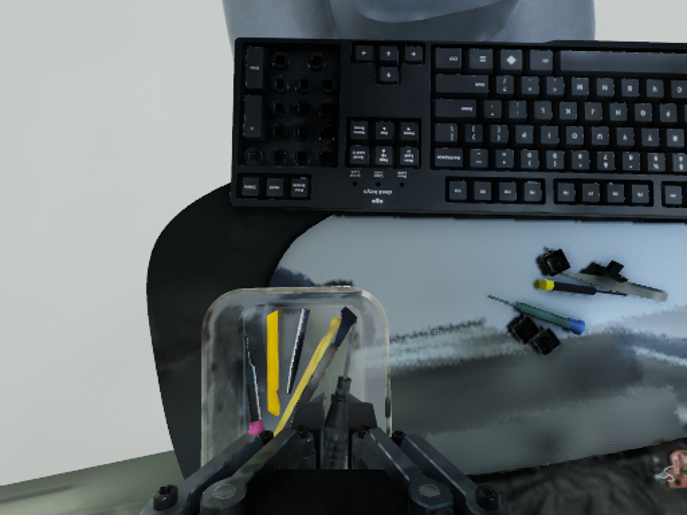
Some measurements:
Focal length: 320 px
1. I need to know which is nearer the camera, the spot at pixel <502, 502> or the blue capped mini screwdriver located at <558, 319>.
the spot at pixel <502, 502>
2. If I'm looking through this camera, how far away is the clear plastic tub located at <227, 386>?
about 0.227 metres
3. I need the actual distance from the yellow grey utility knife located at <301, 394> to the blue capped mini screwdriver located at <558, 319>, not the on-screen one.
about 0.202 metres
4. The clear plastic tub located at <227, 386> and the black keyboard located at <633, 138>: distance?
about 0.355 metres
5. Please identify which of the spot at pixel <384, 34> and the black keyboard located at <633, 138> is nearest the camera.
the black keyboard located at <633, 138>
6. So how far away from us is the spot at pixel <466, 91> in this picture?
about 0.245 metres
